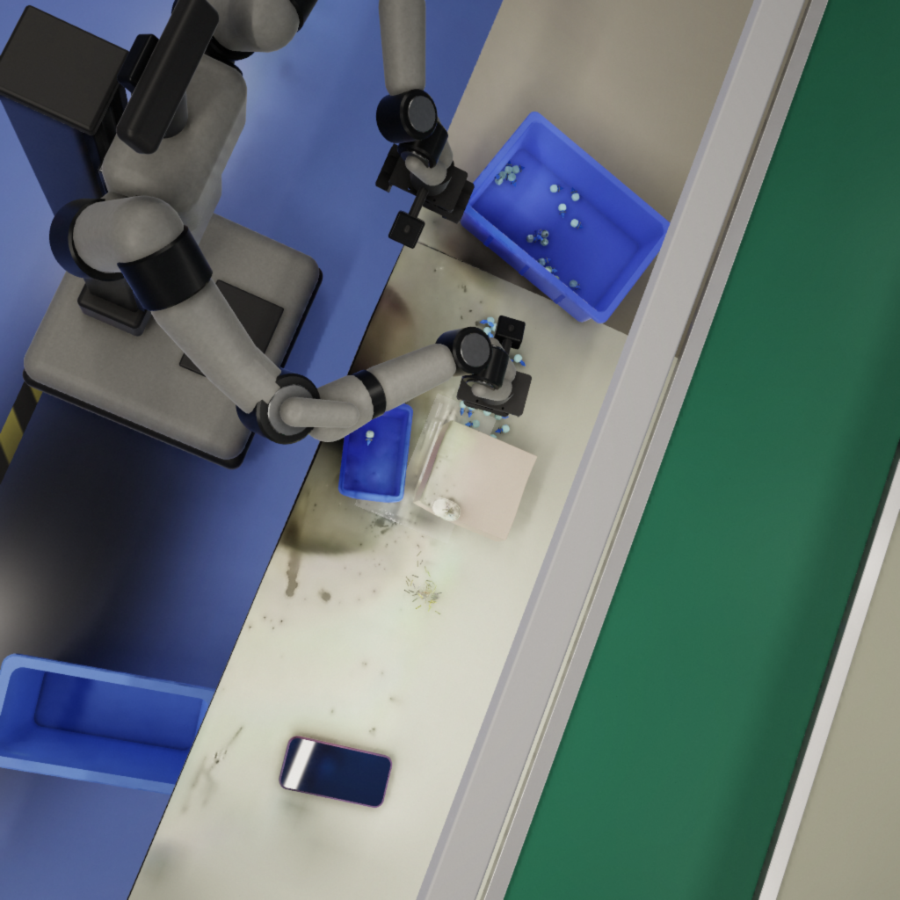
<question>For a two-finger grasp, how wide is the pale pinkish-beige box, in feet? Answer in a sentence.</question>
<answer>The estimated width of the pale pinkish-beige box is 0.5 ft.</answer>
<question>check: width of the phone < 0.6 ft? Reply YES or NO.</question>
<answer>YES.</answer>
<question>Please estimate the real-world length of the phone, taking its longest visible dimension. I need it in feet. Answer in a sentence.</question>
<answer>The longest side of the phone is approximately 0.5 ft.</answer>
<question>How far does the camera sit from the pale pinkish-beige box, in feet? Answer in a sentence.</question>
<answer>In this image, the depth of the pale pinkish-beige box is roughly 5.7 ft.</answer>
